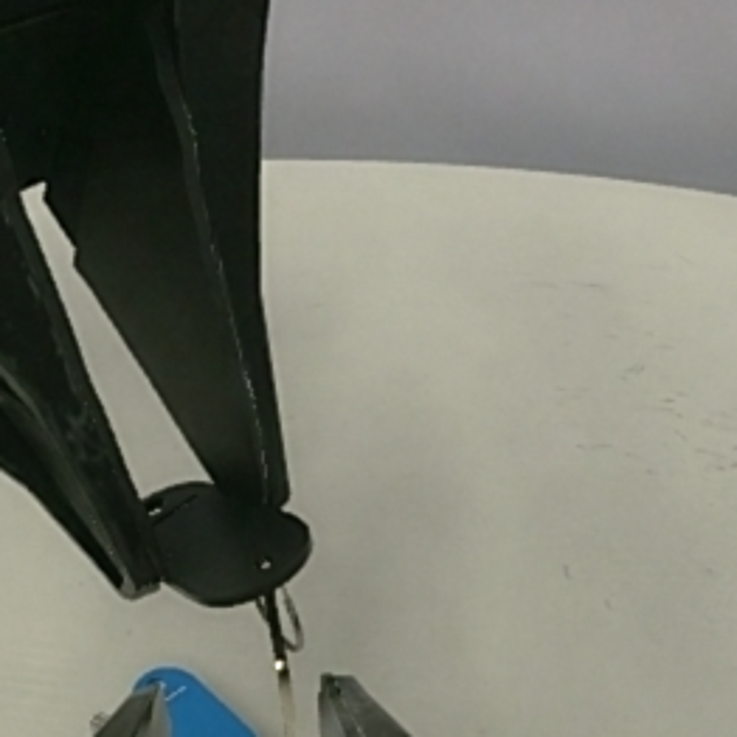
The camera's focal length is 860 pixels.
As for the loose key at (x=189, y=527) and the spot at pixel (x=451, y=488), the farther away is the spot at pixel (x=451, y=488).
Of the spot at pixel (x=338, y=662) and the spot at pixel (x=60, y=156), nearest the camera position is the spot at pixel (x=60, y=156).
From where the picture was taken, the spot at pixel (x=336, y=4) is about 573 millimetres away.
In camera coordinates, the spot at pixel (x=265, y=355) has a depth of 135 millimetres.
